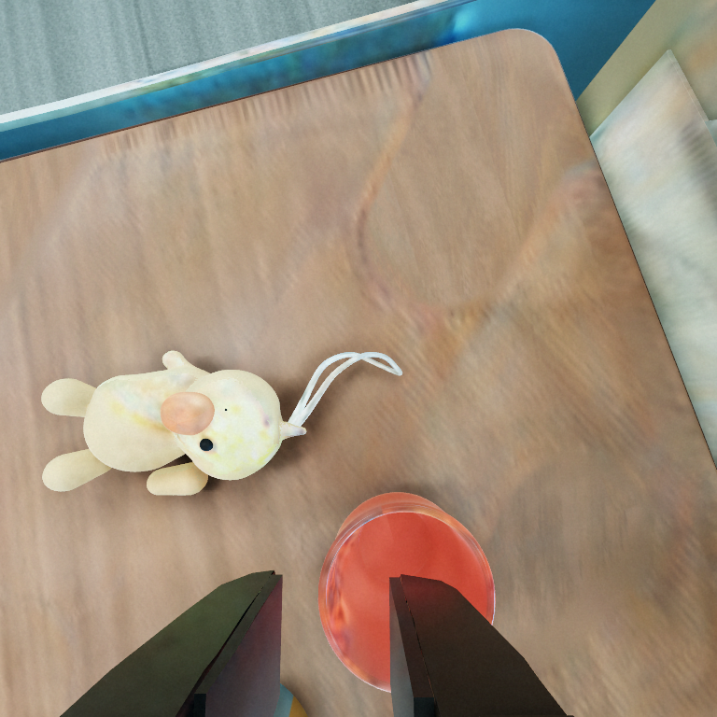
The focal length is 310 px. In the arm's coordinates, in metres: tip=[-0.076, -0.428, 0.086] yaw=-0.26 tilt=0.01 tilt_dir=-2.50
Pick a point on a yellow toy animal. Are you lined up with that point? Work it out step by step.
Yellow toy animal: pixel (219, 416)
Going straight down, the gripper lands at: (343, 550)
Gap right in the image ~ -0.034 m
Gap up in the image ~ 0.045 m
Image right, in the arm's axes = (cos(yaw), sin(yaw)) = (cos(-0.26), sin(-0.26)) = (0.966, -0.257)
Image up, in the arm's axes = (-sin(yaw), cos(yaw)) = (0.257, 0.966)
Move = gap right * image right + gap up * image up = -0.034 * (0.966, -0.257) + 0.045 * (0.257, 0.966) = (-0.021, 0.052) m
Target = tip + move = (-0.076, -0.428) + (-0.021, 0.052) = (-0.097, -0.376) m
Distance to move = sqrt((-0.021)**2 + 0.052**2) = 0.056 m
Lined up (within 0.02 m)? 0.056 >= 0.02, so no
